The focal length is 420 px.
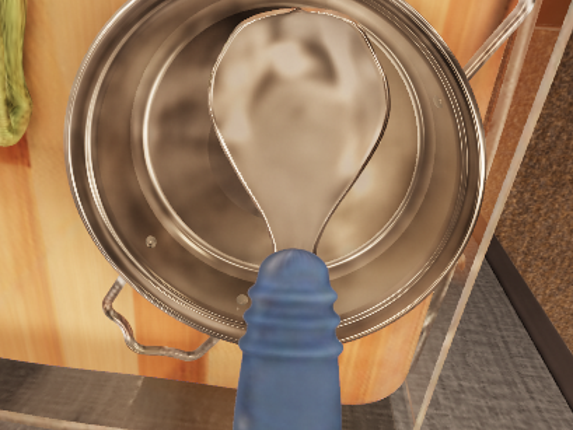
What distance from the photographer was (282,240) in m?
0.08

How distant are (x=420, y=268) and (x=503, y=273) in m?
0.24

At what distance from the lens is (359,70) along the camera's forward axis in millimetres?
81

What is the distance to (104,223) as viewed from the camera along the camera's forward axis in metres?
0.11

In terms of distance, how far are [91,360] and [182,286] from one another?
0.259 feet

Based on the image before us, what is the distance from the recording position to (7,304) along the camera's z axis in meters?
0.16

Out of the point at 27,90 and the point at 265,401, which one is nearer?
the point at 265,401

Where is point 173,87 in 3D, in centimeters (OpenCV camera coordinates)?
(-3.2, -3.6, 12.0)

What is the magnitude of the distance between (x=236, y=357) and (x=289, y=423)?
90mm

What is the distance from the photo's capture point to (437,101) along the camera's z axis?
99mm

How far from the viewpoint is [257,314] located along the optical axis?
8.1 cm

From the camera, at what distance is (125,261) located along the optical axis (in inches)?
4.58

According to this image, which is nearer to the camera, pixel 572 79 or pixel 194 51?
pixel 194 51

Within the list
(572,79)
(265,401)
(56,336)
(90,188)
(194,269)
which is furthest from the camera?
(572,79)

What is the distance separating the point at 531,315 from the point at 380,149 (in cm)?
21.5

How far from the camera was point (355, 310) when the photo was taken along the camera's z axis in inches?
4.79

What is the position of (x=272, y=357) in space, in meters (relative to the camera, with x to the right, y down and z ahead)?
(-0.003, 0.027, 0.080)

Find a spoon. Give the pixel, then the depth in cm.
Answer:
(303, 84), 8.4 cm
